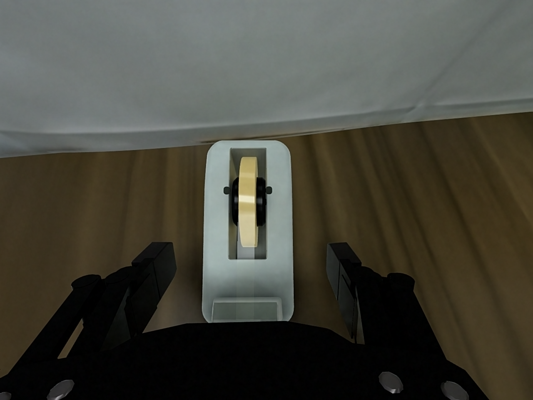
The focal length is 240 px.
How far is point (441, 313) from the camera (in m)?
0.160
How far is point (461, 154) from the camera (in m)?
0.210
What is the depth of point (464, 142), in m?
0.215
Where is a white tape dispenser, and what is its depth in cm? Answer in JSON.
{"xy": [241, 227], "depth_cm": 12.3}
